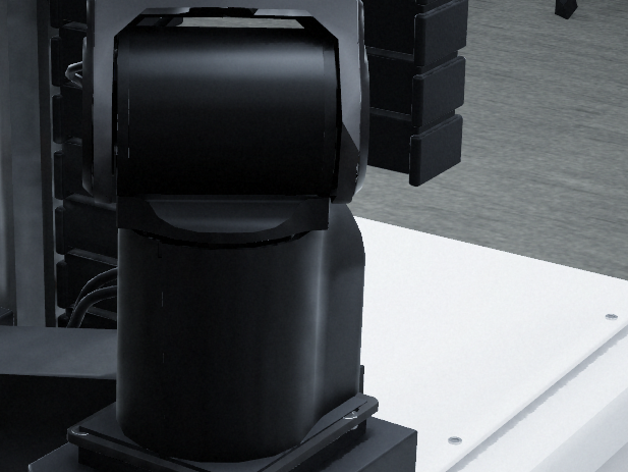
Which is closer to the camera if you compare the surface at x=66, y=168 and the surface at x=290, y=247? The surface at x=290, y=247
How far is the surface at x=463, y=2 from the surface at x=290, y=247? 262 mm
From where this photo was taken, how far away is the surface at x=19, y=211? 1014 mm
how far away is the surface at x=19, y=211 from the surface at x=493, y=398 382 mm
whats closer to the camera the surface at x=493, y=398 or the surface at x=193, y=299 The surface at x=193, y=299
